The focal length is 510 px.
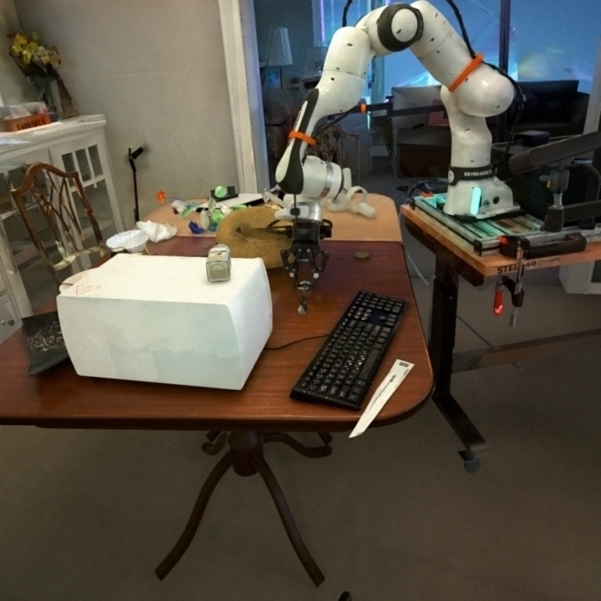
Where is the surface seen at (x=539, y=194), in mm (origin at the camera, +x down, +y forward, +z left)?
(-302, 1456, -679)

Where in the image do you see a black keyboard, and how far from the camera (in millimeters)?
[379, 321], 1195 millimeters

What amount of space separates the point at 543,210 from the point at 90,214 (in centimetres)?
210.6

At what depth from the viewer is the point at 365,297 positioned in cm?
128.7

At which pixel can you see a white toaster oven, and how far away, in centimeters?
(127, 319), 96.1 centimeters

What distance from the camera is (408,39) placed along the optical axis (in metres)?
1.210

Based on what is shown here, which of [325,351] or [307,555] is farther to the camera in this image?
[307,555]

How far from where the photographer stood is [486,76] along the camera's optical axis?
4.327ft

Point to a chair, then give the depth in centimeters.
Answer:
(99, 239), 264.6 centimeters

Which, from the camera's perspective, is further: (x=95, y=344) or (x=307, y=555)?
(x=307, y=555)

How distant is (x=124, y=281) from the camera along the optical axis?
3.331 ft

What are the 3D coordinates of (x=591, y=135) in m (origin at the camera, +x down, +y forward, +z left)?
(-0.267, 0.828, -0.472)

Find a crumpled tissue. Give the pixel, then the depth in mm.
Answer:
(157, 230), 1841 mm

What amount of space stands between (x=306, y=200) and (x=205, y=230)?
667 millimetres

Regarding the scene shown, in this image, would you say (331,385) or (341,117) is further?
(341,117)

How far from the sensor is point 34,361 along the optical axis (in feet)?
3.654

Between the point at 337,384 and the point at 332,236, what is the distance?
0.903 metres

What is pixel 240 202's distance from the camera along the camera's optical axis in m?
2.136

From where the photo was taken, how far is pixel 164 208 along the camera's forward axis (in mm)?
2259

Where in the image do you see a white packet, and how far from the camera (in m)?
[377, 401], 0.944 m

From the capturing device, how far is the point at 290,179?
1271 mm

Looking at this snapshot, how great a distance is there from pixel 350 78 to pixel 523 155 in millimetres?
596
